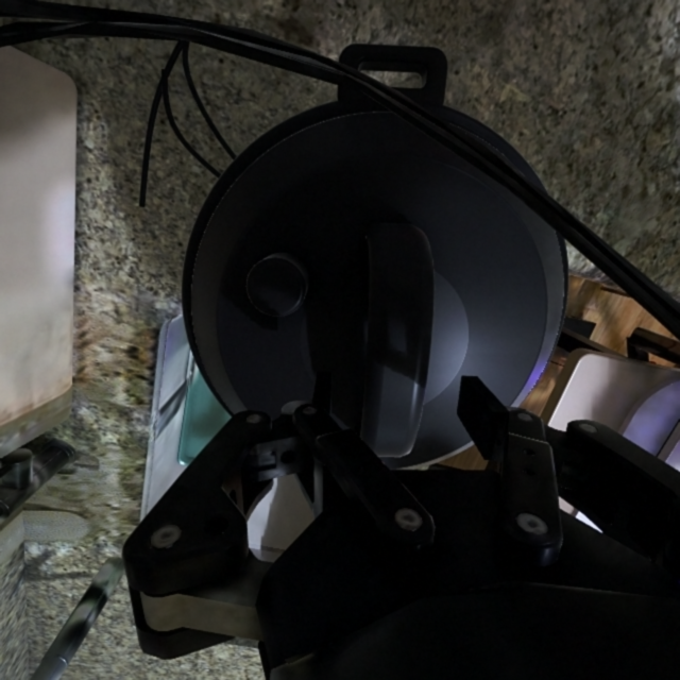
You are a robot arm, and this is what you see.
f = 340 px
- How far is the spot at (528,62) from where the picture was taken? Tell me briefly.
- Its depth is about 36.9 centimetres.
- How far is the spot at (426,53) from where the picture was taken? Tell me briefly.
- Its depth is about 19.4 centimetres.
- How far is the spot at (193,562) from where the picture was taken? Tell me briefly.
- Its depth is about 6.6 centimetres.
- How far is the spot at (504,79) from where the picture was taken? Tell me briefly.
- Its depth is about 37.4 centimetres.
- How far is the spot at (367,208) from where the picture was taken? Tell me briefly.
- Its depth is about 18.3 centimetres.
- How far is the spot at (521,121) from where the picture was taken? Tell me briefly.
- Its depth is about 38.8 centimetres.
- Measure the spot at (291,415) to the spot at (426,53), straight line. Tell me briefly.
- About 21.3 centimetres apart.
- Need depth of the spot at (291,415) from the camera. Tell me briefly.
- I'd estimate 12.7 centimetres.
